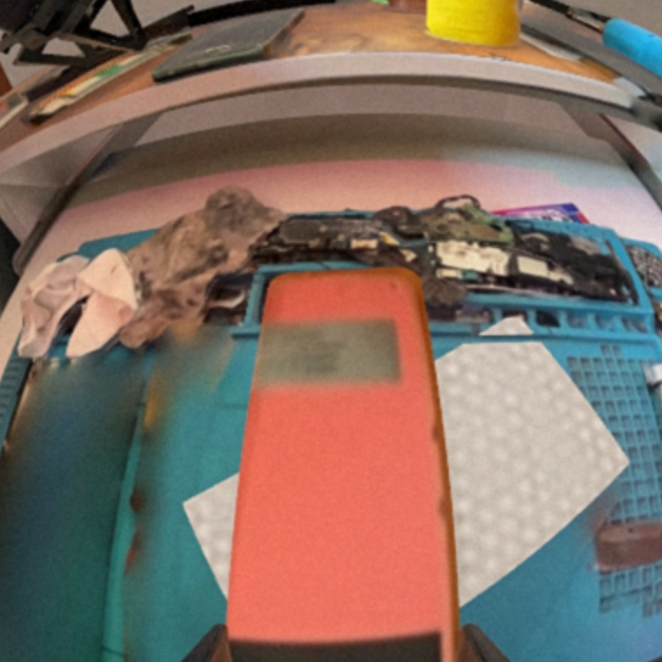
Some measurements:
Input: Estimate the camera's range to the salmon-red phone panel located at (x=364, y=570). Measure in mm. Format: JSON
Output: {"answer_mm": 97}
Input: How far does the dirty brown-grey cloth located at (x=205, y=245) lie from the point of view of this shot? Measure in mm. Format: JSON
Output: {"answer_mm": 216}
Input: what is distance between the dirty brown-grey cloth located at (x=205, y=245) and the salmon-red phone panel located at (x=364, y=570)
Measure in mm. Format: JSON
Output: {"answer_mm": 188}
